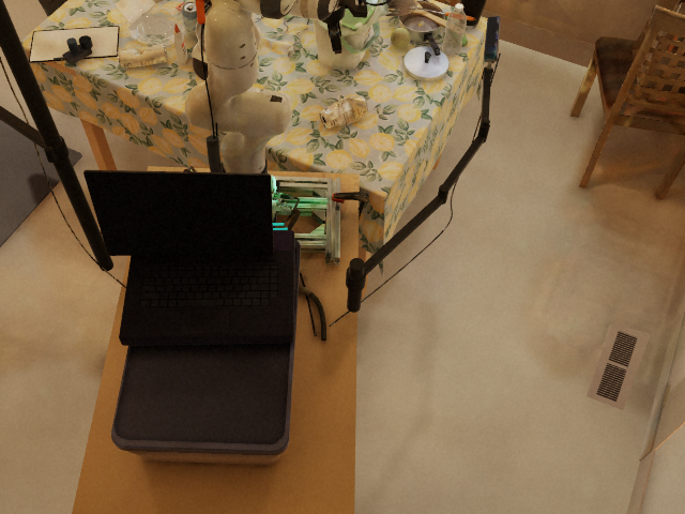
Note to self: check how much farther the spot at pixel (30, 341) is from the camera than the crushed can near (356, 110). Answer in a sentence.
In this image, the spot at pixel (30, 341) is behind the crushed can near (356, 110) by roughly 0.4 metres.
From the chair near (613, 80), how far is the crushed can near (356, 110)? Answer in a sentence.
As the crow flies, the chair near (613, 80) to the crushed can near (356, 110) is 1.2 metres.
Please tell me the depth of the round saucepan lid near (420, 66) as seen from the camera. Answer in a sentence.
The estimated depth of the round saucepan lid near (420, 66) from the camera is 2.5 metres.
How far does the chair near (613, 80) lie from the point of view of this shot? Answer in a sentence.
The z-distance from the camera to the chair near (613, 80) is 3.0 metres.
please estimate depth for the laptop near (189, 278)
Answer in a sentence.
Relative to the camera, the laptop near (189, 278) sits at a depth of 1.7 metres.
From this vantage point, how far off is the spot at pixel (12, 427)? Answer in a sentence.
The range from the camera to the spot at pixel (12, 427) is 2.6 metres.
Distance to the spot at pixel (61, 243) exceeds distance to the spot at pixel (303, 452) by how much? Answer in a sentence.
Depth-wise, the spot at pixel (61, 243) exceeds the spot at pixel (303, 452) by 1.3 metres.
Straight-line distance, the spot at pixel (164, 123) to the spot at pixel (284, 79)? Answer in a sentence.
Taking depth into account, the spot at pixel (164, 123) and the spot at pixel (284, 79) are 0.4 metres apart.
